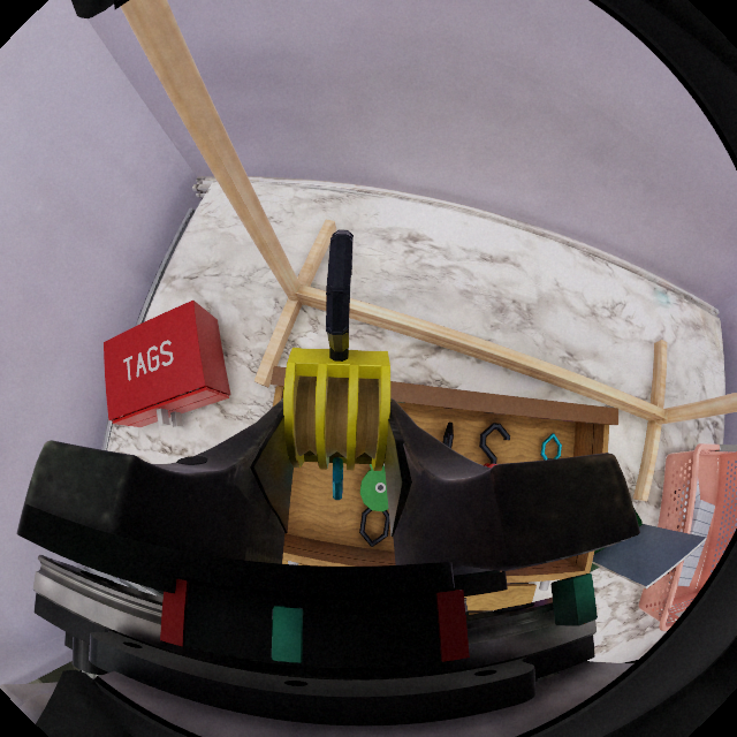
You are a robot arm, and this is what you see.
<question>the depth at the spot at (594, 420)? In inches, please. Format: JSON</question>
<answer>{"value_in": 11.2}</answer>
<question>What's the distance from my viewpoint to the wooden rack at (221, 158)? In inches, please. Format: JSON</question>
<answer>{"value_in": 7.6}</answer>
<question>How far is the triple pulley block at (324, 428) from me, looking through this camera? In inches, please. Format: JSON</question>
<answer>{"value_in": 4.7}</answer>
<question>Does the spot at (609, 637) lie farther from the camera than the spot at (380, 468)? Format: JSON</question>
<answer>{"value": true}</answer>
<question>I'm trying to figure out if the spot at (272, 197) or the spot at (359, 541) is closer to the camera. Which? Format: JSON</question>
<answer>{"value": "spot at (359, 541)"}</answer>
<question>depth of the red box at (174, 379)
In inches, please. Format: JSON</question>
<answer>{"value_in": 14.7}</answer>
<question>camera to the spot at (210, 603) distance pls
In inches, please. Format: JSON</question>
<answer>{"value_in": 1.0}</answer>
